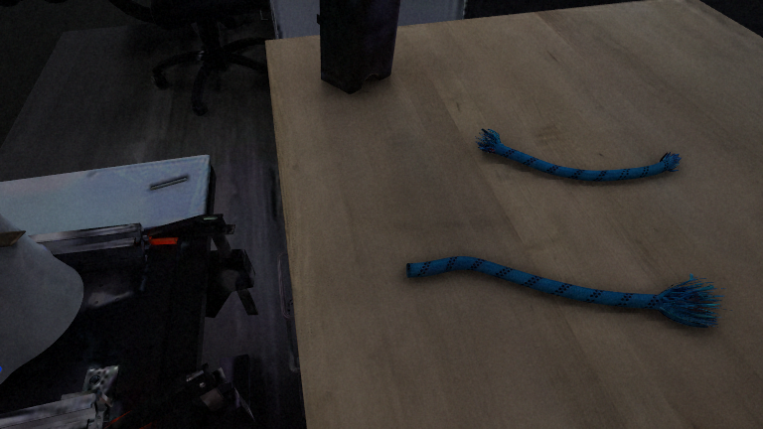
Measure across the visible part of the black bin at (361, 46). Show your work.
Actual span: about 10.4 cm
Opposite edges: (319, 47), (394, 47)
Span in pixels = 394 - 319 = 75 px
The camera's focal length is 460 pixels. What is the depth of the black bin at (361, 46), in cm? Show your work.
Depth = focal length * actual span / span in pixels = 460 * 10.4 / 75 = 63.8 cm
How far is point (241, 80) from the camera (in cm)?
230.1
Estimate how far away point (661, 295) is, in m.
0.410
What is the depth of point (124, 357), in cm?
52.1
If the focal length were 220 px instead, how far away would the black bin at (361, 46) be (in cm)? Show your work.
Depth = focal length * actual span / span in pixels = 220 * 10.4 / 75 = 30.5 cm
